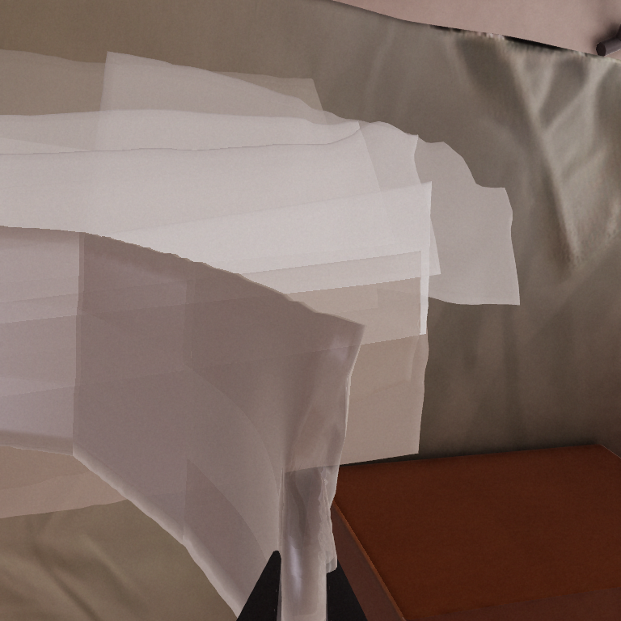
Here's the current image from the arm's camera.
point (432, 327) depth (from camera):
38.7 centimetres.
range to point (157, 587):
38.4 centimetres.
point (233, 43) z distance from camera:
31.4 centimetres.
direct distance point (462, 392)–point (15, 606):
29.8 centimetres.
